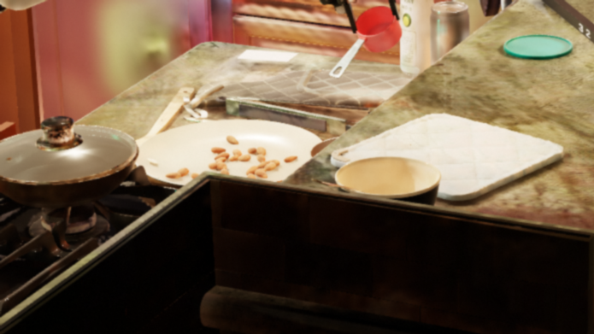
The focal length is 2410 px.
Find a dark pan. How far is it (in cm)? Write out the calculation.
Position in the image: (36, 199)
Edges: (12, 199), (132, 169)
Apparent size = sqrt((132 - 12)^2 + (199 - 169)^2) = 124 px
True size: about 15.3 cm
Distance from the camera = focal length * true size / apparent size = 2410 * 15.3 / 124 = 297.4 cm
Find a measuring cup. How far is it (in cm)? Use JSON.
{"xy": [383, 32], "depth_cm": 296.1}
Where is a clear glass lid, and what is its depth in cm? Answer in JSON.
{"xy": [57, 137], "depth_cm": 301.5}
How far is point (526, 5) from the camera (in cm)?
334.7
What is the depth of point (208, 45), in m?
3.75
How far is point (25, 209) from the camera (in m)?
3.14
